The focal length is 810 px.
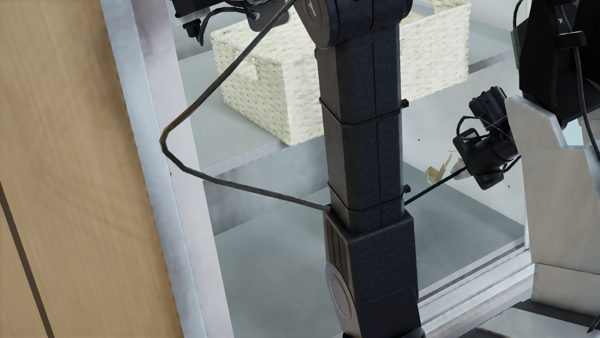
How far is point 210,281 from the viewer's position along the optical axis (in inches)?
46.88

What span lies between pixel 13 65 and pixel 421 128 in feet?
4.30

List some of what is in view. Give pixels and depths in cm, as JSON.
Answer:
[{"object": "gift bag", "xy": [435, 173], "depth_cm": 179.6}]

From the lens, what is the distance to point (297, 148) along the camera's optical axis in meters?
1.93

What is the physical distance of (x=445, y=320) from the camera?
1.56 m

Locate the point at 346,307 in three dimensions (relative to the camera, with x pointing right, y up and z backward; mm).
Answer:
(43, -128, -751)

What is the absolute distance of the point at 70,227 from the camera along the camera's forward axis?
2.938ft

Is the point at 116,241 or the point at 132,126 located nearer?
the point at 116,241

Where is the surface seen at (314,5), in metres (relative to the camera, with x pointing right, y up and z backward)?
(0.010, 0.116, -0.574)

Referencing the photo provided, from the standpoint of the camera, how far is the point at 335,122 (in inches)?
25.16

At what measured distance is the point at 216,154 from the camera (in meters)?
1.28

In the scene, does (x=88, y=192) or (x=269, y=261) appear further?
(x=269, y=261)

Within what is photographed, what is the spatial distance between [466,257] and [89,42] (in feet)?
3.54

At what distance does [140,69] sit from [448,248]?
3.123 feet

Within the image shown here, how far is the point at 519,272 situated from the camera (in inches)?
65.00

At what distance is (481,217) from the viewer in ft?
6.00

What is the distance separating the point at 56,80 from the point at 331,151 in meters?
0.33

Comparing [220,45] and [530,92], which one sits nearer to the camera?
[530,92]
